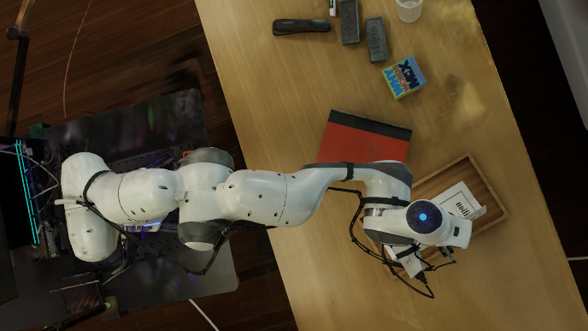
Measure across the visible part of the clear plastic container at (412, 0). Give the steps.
Real size ≈ 6.7 cm
Opposite edges: (395, 0), (423, 0)
Size in pixels = 423 − 395 = 28 px
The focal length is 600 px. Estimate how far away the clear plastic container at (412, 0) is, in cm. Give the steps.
Depth = focal length × real size / size in pixels = 600 × 6.7 / 28 = 143.6 cm
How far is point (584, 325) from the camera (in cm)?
157.1
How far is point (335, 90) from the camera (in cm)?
174.8
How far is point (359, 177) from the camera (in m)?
1.27
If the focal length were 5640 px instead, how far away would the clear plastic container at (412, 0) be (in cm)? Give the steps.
Depth = focal length × real size / size in pixels = 5640 × 6.7 / 28 = 1349.6 cm
